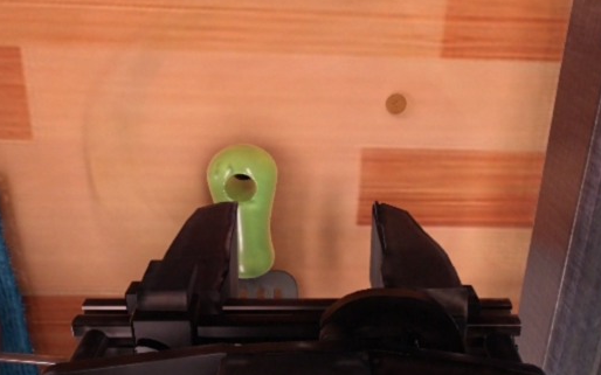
[INFO] camera range to the spot at (64, 78) (cm): 19.9
[INFO] nearer of the spot at (194, 19) and the spot at (485, 312): spot at (485, 312)
[INFO] the spot at (315, 29) to the spot at (67, 313) dist (cm): 13.8
[INFO] the spot at (20, 116) ↔ the spot at (64, 78) distance (cm): 2.0
[INFO] the spot at (67, 313) depth value (cm): 23.4
[INFO] distance camera to the spot at (20, 116) (cm): 20.4
[INFO] Euclidean distance the spot at (485, 312) to the spot at (194, 19) (cm): 12.1
[INFO] camera depth of the spot at (6, 285) (cm): 22.1
